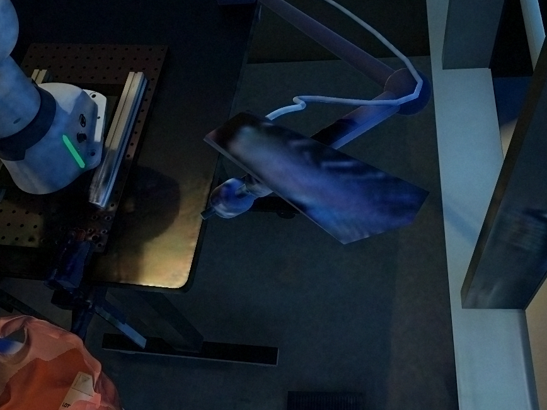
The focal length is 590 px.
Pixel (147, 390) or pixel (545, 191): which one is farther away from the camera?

Pixel (147, 390)

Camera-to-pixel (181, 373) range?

Roughly 1.89 metres

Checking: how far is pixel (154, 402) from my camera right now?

Roughly 1.86 metres

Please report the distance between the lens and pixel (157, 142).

Roughly 1.10 metres

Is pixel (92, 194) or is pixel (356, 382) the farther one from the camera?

Pixel (356, 382)

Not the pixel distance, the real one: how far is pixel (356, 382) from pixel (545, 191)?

Roughly 0.88 metres

